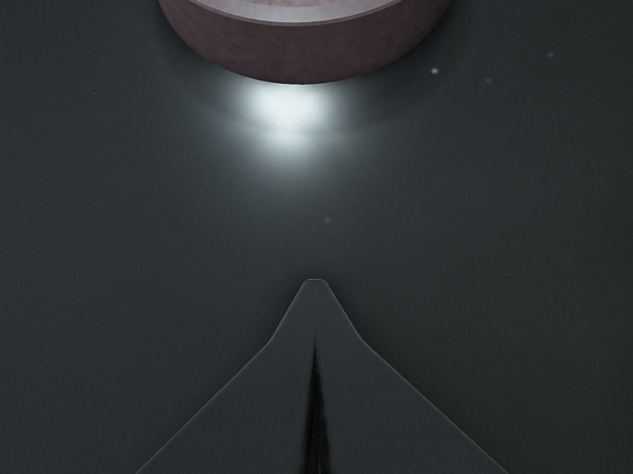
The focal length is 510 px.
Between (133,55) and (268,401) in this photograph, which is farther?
(133,55)

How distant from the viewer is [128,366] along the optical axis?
0.392 feet

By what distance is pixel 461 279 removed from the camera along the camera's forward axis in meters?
0.124

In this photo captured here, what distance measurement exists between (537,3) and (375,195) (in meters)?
0.080

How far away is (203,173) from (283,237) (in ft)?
0.093

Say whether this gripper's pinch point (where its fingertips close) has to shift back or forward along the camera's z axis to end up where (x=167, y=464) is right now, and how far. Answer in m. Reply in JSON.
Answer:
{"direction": "back", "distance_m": 0.066}

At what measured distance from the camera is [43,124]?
143 mm

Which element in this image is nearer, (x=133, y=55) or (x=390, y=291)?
(x=390, y=291)

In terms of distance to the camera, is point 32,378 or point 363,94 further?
point 363,94

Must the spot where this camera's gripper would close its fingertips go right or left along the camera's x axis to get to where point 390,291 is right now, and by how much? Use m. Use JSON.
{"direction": "right", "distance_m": 0.018}

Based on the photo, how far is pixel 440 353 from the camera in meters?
0.118

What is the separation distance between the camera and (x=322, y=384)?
68 millimetres

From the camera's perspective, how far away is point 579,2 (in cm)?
15.2

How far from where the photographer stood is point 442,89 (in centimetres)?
14.3

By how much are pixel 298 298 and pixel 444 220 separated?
0.049 meters

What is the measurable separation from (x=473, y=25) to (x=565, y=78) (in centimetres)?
3.1

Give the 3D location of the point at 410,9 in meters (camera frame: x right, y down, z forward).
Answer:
(0.024, -0.058, 0.129)

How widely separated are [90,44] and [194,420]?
0.132 metres

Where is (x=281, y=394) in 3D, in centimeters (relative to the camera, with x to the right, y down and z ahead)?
(-0.5, 2.0, 6.6)

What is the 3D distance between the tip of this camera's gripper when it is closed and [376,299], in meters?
0.015

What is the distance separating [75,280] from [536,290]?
0.114 m

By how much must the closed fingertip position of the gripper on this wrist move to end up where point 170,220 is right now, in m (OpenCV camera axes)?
(-0.038, -0.019, 0.013)

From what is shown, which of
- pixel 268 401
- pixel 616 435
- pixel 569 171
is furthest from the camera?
pixel 569 171

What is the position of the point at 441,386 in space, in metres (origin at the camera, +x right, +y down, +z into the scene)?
(0.029, 0.034, 0.116)

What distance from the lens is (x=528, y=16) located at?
15.0 cm

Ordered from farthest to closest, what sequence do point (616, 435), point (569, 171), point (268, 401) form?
point (569, 171) → point (616, 435) → point (268, 401)

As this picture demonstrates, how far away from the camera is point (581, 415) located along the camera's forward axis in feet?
0.371
